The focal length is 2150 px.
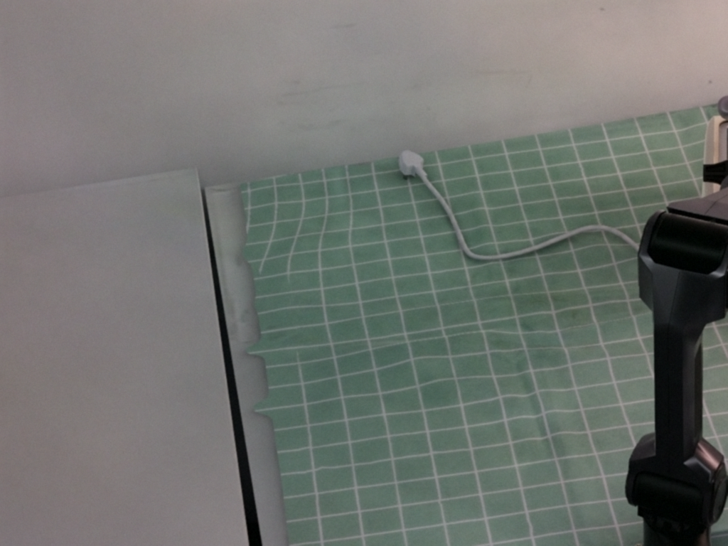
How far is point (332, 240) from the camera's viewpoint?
2.842 metres

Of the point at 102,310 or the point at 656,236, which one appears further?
the point at 102,310

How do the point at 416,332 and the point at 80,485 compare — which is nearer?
the point at 80,485

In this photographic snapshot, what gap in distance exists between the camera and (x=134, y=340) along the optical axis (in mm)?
2680

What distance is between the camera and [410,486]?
97.33 inches

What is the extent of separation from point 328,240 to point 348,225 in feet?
0.144

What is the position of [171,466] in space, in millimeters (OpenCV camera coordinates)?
(-224, 225, 2496)

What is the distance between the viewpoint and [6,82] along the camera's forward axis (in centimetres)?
284.0

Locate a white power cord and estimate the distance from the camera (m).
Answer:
(408, 157), 2.916 m

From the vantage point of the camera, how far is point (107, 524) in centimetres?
243.1

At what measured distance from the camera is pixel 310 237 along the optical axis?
2854 millimetres

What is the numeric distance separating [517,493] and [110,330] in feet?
1.914

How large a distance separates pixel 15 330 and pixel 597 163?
2.688ft

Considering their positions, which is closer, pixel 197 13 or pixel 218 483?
pixel 218 483

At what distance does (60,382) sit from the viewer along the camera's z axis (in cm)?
263.1

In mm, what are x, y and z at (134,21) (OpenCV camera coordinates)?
(-300, -329, 2811)

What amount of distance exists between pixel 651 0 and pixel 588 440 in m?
0.701

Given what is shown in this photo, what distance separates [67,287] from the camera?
2777 millimetres
